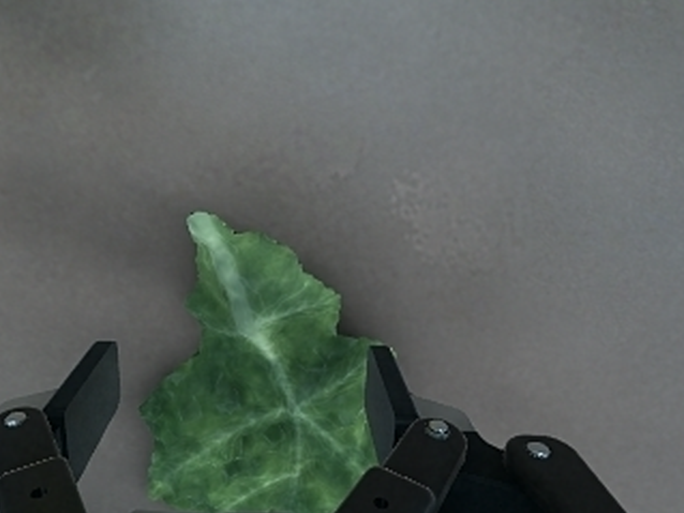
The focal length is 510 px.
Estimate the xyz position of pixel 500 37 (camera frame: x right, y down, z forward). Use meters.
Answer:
(0.057, -0.085, 0.204)

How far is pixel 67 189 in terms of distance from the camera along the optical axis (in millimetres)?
197

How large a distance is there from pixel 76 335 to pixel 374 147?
0.513 ft

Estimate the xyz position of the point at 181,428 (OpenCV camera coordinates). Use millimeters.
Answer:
(-74, 75, 218)

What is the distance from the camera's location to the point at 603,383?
25.9 cm

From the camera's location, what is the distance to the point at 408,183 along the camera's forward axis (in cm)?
21.7

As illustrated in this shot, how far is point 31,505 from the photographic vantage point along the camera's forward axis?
0.076 meters

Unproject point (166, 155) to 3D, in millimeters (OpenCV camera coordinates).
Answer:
(-76, -42, 199)

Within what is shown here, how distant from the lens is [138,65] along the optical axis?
187 mm

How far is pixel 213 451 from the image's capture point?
0.736 ft

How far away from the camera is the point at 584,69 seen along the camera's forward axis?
0.212 metres

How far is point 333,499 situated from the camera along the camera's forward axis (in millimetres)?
246

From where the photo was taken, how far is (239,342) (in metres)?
0.211
